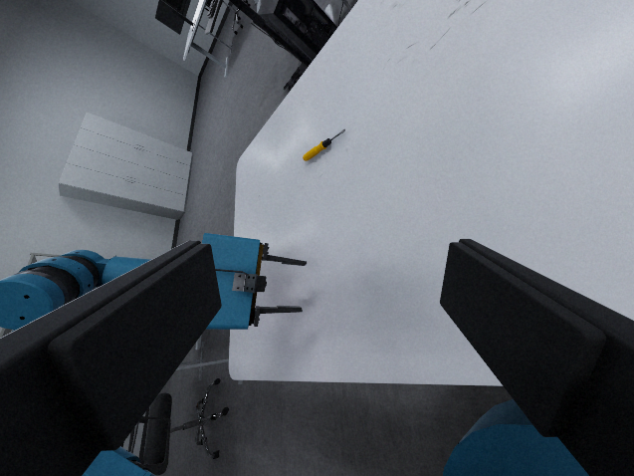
Please tell me whether the point at (x=260, y=362) or the point at (x=107, y=437) is farther from the camera.

The more distant is the point at (x=260, y=362).

Please tell me whether the point at (x=431, y=204) or the point at (x=261, y=301) is farther from the camera.

The more distant is the point at (x=261, y=301).

Please tell me whether the point at (x=544, y=470) or the point at (x=343, y=466) is farther from the camera.

The more distant is the point at (x=343, y=466).

How far from the point at (x=295, y=251) is the point at (x=107, y=437)? Report lengths in cm. Roughly is fine.

Roughly 52 centimetres.

From where this photo was taken, how far away is the point at (x=295, y=251)? Report lengths in cm. Roughly is fine.

Somewhere near 56 centimetres.

Estimate how far the point at (x=431, y=204) lies from the point at (x=343, y=466) in the physical scene. Report lengths in cm. Roughly is fine.

Approximately 144 centimetres.

